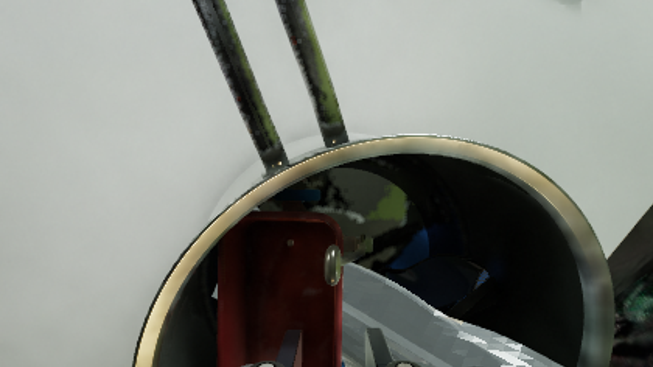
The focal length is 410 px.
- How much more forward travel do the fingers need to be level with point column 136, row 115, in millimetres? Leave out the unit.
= 39
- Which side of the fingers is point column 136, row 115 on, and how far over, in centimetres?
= left by 9.8
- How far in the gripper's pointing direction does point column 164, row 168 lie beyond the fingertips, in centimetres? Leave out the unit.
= 4.8
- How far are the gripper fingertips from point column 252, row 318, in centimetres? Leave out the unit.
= 4.2
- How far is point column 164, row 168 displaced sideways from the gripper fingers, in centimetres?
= left by 8.8
